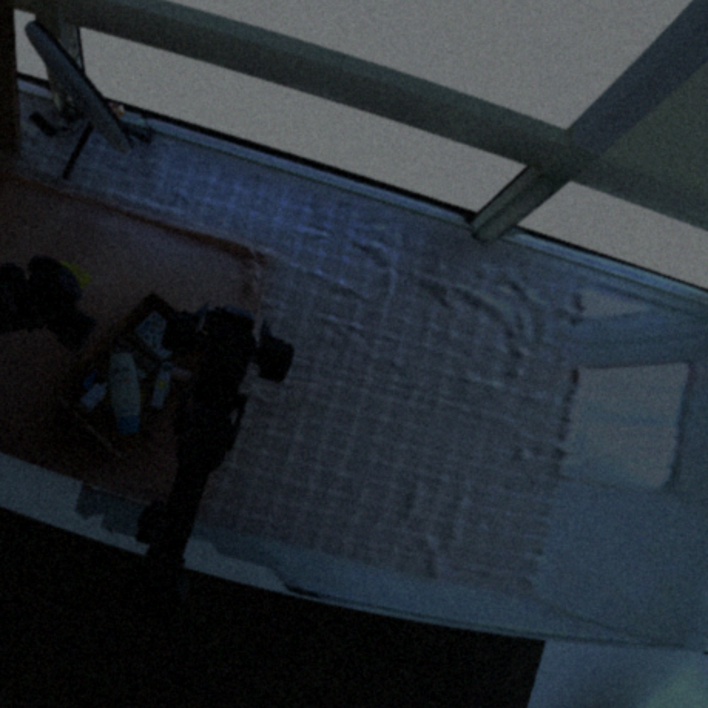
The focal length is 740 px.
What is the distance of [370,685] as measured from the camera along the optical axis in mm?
2078

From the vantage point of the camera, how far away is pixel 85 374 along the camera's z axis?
1.319m

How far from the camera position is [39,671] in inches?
72.58

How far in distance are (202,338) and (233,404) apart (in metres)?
0.160

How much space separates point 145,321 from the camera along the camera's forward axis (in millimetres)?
1340

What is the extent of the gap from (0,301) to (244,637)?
4.559 ft

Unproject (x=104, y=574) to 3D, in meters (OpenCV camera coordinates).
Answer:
(-0.664, 0.638, 1.943)

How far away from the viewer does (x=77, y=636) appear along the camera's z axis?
1.892m

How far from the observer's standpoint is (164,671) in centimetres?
193.7

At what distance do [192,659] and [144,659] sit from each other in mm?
132

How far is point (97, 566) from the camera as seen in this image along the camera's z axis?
1.942m

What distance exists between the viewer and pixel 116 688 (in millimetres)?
1893

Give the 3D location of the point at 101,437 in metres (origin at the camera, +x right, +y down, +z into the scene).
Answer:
(-0.447, 0.161, 1.284)

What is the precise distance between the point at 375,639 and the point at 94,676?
79.7 cm

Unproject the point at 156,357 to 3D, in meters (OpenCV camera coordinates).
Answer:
(-0.367, 0.011, 1.360)

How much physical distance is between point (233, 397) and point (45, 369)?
1.833 ft

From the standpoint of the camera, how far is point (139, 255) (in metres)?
1.387
